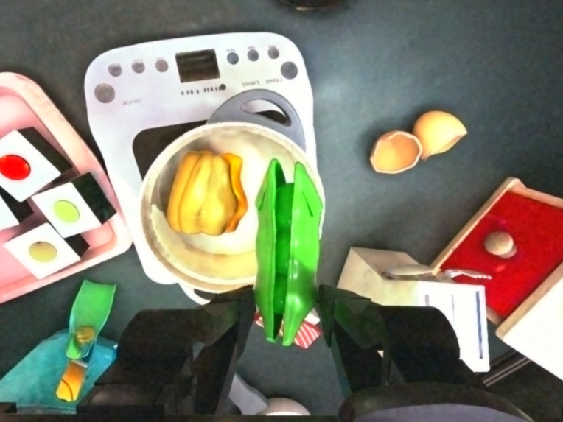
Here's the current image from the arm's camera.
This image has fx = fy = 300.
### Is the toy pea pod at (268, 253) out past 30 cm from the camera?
no

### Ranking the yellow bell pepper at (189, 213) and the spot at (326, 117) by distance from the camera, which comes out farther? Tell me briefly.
The spot at (326, 117) is deeper.

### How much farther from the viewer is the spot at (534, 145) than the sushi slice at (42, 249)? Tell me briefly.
10.4 cm, approximately.

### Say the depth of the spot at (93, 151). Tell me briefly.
It's about 23.1 cm away.

